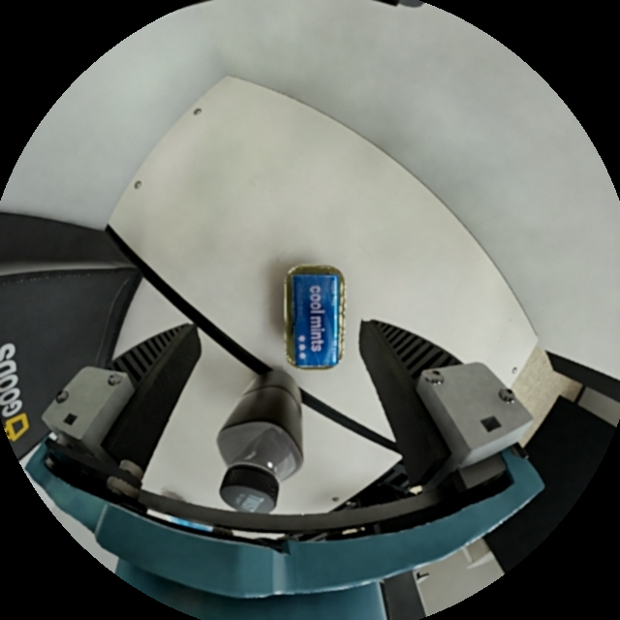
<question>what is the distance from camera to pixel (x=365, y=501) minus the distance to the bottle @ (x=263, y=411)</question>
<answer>around 12.0 centimetres</answer>
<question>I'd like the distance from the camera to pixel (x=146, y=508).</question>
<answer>around 3.5 centimetres</answer>
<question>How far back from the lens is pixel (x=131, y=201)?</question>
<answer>around 23.1 centimetres</answer>
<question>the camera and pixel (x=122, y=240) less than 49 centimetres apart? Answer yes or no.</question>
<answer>yes</answer>
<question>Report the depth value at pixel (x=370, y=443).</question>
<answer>around 28.4 centimetres</answer>
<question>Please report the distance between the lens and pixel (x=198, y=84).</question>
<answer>around 18.2 centimetres</answer>
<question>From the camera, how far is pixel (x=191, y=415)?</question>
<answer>around 27.6 centimetres</answer>
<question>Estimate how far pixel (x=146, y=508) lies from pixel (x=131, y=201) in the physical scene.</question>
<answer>around 36.3 centimetres</answer>
